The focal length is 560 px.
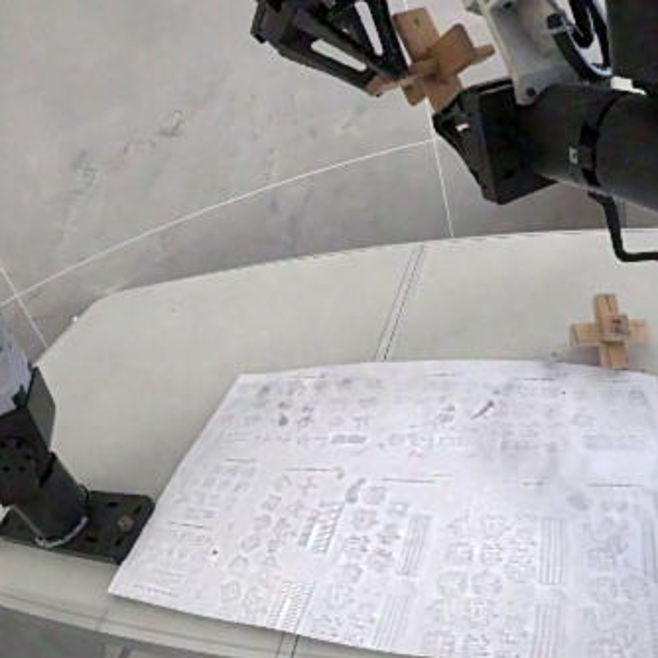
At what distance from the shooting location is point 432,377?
511 millimetres

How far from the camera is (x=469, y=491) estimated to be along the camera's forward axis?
1.263ft

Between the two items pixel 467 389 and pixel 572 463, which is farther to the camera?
pixel 467 389

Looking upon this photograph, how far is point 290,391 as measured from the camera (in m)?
0.557

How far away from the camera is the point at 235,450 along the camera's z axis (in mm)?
502

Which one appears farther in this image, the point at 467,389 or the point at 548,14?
the point at 467,389

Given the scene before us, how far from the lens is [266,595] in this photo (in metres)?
0.352

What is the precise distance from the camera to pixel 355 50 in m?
0.326

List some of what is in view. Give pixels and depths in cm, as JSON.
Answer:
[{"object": "light wooden burr puzzle", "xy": [611, 349], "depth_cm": 45.0}, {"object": "white printed paper sheet", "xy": [479, 487], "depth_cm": 38.5}]

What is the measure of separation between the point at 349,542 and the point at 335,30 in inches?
13.45

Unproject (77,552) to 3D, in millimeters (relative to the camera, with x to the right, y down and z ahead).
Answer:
(-227, 183, 432)

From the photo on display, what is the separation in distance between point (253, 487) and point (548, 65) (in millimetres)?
379

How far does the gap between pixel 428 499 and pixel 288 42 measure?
342 mm

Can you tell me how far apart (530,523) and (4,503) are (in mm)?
420

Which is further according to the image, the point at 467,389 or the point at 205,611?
the point at 467,389

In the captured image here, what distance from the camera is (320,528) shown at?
15.39 inches

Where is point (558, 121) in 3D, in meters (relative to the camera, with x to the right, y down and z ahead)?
(0.108, -0.107, 0.251)

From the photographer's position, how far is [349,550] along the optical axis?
0.369m
